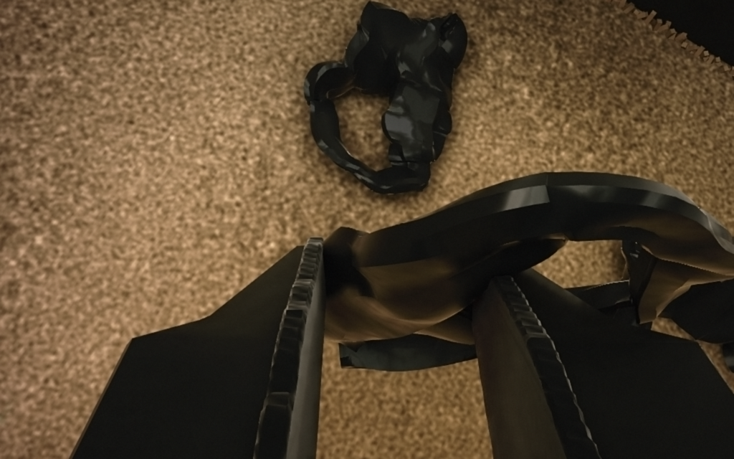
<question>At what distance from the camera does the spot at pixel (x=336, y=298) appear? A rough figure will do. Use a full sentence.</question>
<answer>The camera is separated from the spot at pixel (x=336, y=298) by 10cm.</answer>
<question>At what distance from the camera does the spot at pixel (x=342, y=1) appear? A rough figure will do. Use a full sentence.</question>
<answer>The camera is separated from the spot at pixel (x=342, y=1) by 31cm.</answer>
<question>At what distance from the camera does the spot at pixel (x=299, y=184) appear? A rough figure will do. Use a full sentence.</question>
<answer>The camera is separated from the spot at pixel (x=299, y=184) by 28cm.</answer>
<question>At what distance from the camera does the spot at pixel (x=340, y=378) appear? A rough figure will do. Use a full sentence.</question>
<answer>The camera is separated from the spot at pixel (x=340, y=378) by 27cm.</answer>
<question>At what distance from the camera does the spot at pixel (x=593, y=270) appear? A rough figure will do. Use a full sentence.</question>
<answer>The camera is separated from the spot at pixel (x=593, y=270) by 30cm.</answer>
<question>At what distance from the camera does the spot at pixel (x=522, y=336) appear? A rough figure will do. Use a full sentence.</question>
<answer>The camera is separated from the spot at pixel (x=522, y=336) by 6cm.</answer>
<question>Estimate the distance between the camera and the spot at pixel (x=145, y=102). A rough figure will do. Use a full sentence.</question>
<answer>The depth of the spot at pixel (x=145, y=102) is 28cm.</answer>
